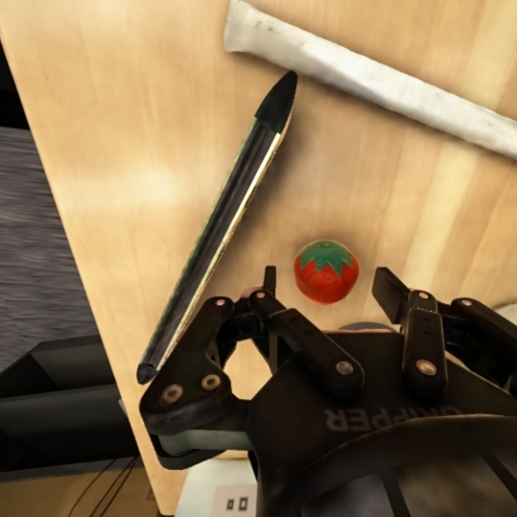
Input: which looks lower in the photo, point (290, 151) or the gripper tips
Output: The gripper tips are lower in the photo.
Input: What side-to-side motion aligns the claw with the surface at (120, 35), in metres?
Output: For the surface at (120, 35): 0.115 m left.
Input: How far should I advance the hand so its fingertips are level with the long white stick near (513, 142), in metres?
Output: The long white stick near (513, 142) is 0.006 m ahead.
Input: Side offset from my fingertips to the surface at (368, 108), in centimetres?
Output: Should be 2.6 cm right.
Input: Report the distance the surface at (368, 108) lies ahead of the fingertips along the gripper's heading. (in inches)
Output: 0.8 in forward.
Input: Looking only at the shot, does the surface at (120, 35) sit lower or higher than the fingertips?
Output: The surface at (120, 35) is higher in the shot.
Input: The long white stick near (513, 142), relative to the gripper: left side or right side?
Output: Looks like right.
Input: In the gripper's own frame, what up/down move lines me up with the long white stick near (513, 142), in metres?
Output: The up/down offset of the long white stick near (513, 142) from the tool axis, in the end effector's frame, is 0.084 m up.
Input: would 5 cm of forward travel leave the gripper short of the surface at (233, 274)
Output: No
